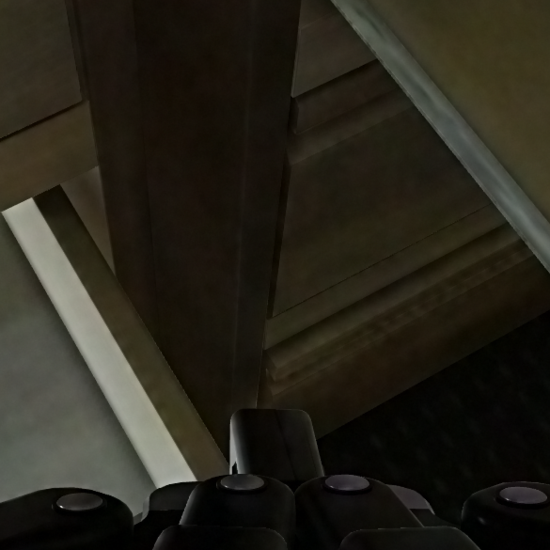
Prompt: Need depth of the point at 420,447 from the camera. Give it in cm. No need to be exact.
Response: 89 centimeters.

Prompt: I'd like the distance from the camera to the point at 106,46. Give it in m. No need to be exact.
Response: 0.36 meters.

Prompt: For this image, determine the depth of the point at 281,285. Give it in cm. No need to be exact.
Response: 58 centimeters.

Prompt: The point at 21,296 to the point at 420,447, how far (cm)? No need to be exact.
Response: 41 centimeters.

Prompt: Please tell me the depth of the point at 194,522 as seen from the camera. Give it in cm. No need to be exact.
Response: 11 centimeters.

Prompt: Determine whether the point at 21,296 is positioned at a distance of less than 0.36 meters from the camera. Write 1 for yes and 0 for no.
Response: 0

